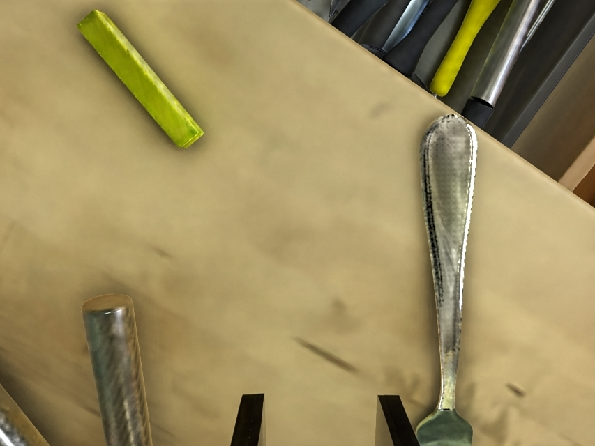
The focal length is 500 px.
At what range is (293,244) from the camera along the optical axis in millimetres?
212

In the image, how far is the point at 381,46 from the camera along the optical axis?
350 mm

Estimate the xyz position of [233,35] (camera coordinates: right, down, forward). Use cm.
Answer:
(-2.4, -7.1, 18.8)

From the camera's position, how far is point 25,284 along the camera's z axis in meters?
0.222

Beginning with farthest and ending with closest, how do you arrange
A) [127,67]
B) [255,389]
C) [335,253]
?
[255,389], [335,253], [127,67]

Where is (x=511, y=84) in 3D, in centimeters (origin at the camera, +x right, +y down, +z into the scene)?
(15.2, -9.8, 35.1)

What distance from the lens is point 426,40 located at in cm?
34.1

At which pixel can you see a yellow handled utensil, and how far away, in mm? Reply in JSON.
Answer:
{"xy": [457, 58], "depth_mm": 344}

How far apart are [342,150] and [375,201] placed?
2.6 centimetres

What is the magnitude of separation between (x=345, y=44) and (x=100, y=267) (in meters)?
0.140

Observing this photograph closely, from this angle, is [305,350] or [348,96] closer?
[348,96]

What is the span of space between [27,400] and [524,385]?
0.774 ft

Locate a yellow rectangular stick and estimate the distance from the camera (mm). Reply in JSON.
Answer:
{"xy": [102, 31], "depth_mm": 179}

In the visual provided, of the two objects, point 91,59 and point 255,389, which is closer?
point 91,59

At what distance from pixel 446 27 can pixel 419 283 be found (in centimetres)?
22.6

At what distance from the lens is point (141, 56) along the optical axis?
0.627 feet

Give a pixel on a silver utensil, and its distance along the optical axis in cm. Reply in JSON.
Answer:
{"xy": [450, 180], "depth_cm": 19.9}

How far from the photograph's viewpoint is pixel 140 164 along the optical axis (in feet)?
0.669

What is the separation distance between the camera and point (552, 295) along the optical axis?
0.215 metres

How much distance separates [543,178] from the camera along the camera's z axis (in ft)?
0.655
